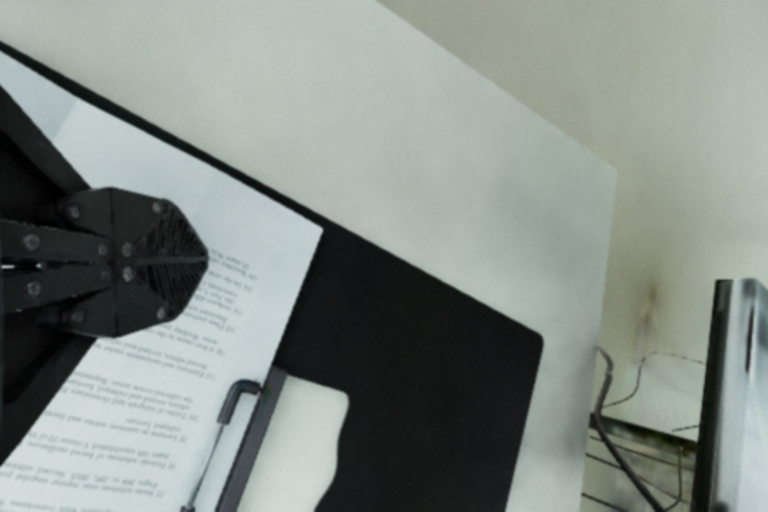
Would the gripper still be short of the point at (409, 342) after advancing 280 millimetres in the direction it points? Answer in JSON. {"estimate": false}
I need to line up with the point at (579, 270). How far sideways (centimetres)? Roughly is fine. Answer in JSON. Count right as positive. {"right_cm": 32}
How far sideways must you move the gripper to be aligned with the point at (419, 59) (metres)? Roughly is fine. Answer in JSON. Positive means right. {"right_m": 0.13}
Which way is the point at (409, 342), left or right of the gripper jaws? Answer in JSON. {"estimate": "right"}
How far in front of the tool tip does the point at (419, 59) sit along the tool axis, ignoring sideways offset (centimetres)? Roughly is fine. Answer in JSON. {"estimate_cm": 14}
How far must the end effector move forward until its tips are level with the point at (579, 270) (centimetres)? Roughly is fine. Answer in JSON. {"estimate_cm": 27}
